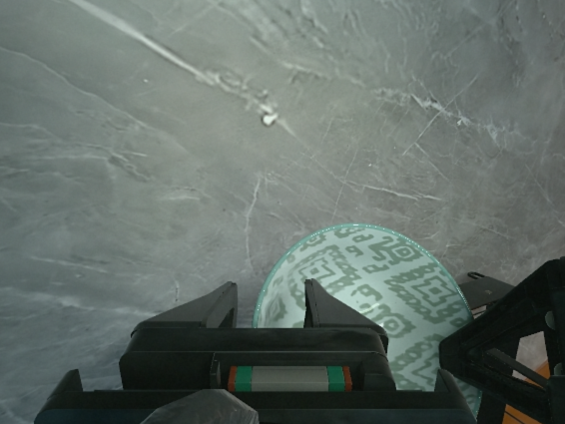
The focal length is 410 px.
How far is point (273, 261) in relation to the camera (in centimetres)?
39.1

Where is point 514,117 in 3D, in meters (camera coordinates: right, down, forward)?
(0.297, -0.121, 0.521)

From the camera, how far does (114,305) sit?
1.067 feet

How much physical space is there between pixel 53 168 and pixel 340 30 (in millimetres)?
264

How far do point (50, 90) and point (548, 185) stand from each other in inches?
25.15

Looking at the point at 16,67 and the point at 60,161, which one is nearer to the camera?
the point at 16,67

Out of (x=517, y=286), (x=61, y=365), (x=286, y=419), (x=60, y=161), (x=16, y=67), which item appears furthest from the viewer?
(x=61, y=365)

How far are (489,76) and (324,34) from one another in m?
0.24

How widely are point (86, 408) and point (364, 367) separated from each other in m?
0.07

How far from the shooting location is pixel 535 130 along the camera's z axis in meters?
0.55

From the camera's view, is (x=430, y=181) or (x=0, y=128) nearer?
(x=0, y=128)

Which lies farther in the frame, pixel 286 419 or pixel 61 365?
pixel 61 365

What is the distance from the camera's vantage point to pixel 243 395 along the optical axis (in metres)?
0.09

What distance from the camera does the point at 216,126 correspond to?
332 millimetres

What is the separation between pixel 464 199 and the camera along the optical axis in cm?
51.1

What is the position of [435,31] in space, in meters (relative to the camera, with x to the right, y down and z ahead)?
(0.158, -0.187, 0.422)

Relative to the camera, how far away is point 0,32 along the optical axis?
0.826 ft

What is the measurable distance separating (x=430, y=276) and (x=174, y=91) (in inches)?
8.87

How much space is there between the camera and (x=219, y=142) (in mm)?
336

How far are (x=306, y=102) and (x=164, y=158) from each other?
0.14 meters

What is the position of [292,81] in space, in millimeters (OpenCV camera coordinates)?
(9, -114, 356)

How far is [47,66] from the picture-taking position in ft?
0.88

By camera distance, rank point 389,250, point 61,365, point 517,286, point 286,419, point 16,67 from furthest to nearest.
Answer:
point 61,365, point 16,67, point 389,250, point 517,286, point 286,419
